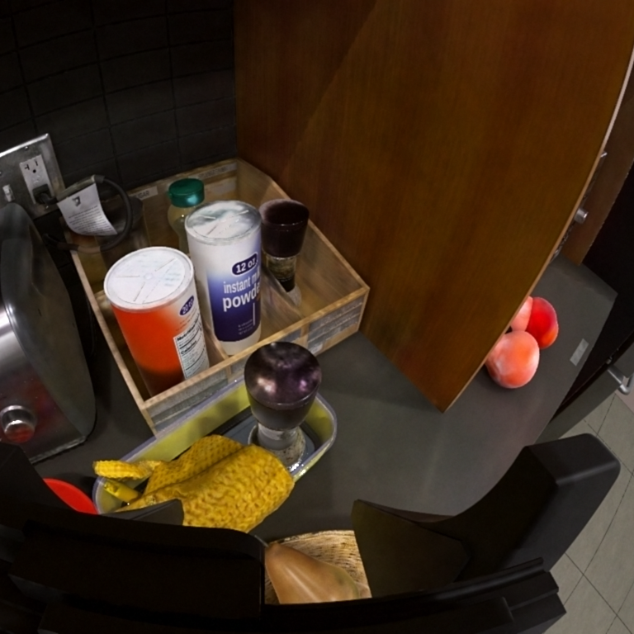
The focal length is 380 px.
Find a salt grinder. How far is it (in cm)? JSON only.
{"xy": [273, 398], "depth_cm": 26.7}
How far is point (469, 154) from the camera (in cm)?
25.8
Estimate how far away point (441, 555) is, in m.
0.069
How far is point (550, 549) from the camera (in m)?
0.048
